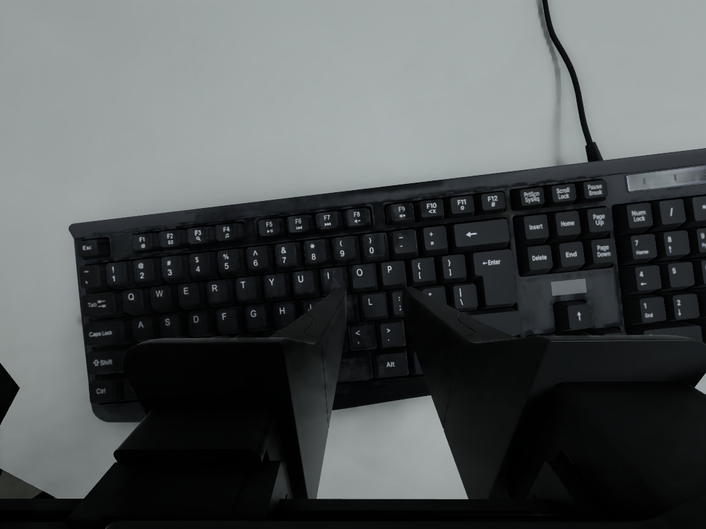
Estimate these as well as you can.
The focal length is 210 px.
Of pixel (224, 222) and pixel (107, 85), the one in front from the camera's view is pixel (224, 222).
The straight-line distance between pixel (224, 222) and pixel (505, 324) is 19.3 centimetres.
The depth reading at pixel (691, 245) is 13.1 centimetres.
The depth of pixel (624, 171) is 13.5 centimetres.
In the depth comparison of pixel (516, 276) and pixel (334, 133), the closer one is pixel (516, 276).
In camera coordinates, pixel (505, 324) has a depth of 13.2 centimetres.
